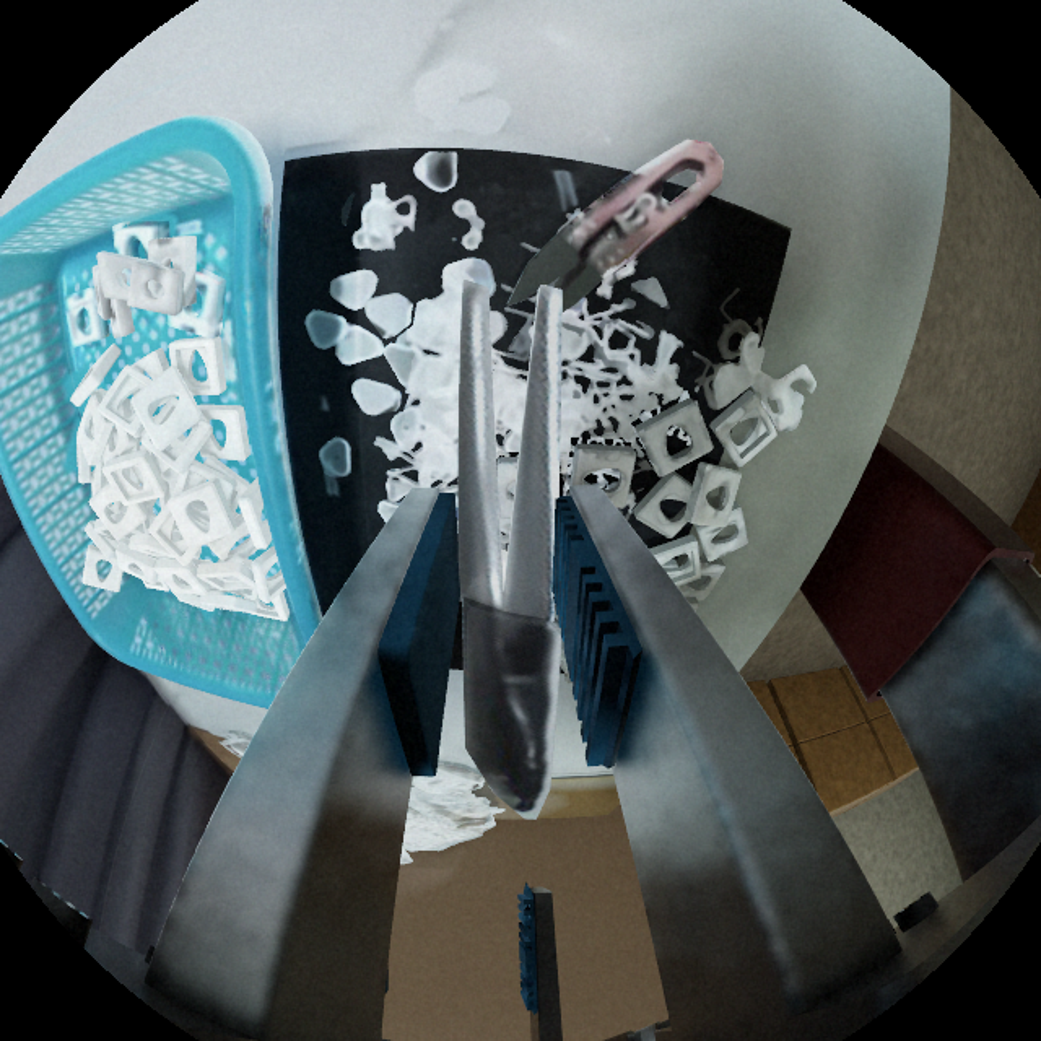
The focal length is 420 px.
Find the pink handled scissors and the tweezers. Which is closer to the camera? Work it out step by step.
Pink handled scissors: at (594, 259), depth ~ 13.4 cm
Tweezers: at (509, 672), depth ~ 9.1 cm
Comparison: 9.1 < 13.4
Closer: tweezers
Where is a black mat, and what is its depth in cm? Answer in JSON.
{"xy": [545, 200], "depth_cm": 12.5}
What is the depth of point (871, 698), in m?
0.20
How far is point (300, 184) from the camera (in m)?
0.11
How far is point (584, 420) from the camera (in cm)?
17.8
